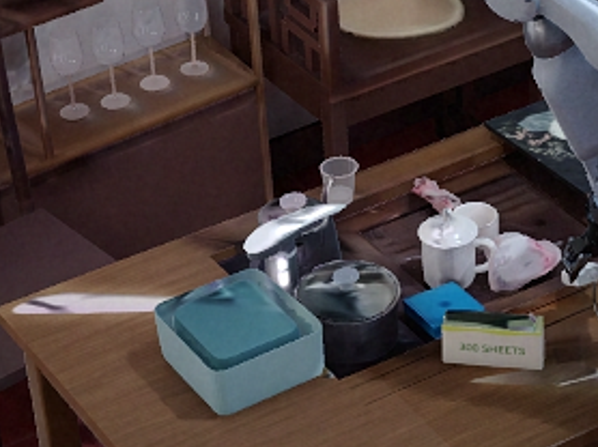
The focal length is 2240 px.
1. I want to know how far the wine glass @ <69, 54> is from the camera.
449 cm.
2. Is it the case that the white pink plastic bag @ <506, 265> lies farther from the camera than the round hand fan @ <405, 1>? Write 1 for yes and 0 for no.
0
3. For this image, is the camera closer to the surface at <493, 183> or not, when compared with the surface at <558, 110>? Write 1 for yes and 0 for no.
0
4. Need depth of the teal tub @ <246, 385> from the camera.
331 cm.
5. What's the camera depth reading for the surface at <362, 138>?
525 cm.
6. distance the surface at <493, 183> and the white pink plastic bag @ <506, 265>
33 cm.
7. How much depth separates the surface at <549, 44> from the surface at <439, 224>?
53 cm.
